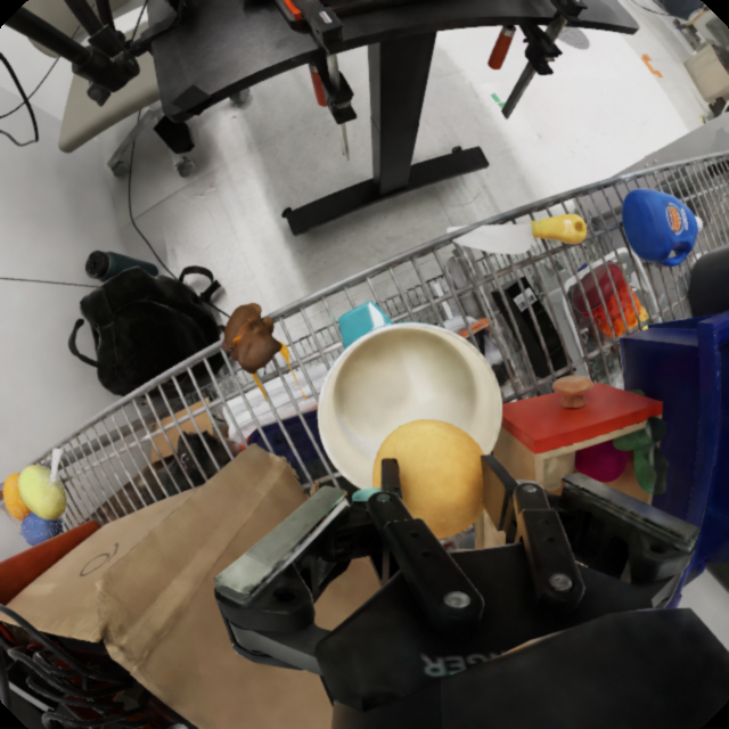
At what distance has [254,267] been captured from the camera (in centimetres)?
98.9

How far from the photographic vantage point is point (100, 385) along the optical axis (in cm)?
67.6

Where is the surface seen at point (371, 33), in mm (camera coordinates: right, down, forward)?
(7, -299, 206)

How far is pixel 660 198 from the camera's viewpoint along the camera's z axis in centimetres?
20.6

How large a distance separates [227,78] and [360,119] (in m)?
0.900

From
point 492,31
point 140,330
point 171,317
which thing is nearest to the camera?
point 140,330

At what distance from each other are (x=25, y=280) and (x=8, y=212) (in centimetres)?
21.5

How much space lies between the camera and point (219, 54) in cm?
21.0

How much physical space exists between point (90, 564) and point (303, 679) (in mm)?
188

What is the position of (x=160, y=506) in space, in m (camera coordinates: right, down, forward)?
(-0.201, 0.140, 0.275)

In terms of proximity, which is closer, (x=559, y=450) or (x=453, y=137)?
(x=559, y=450)

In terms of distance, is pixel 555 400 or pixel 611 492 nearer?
pixel 611 492

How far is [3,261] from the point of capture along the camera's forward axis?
1.442 ft

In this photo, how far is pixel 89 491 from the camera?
0.510m

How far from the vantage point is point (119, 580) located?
4.44 inches

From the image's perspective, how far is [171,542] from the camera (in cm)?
15.3

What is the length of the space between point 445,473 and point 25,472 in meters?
0.492
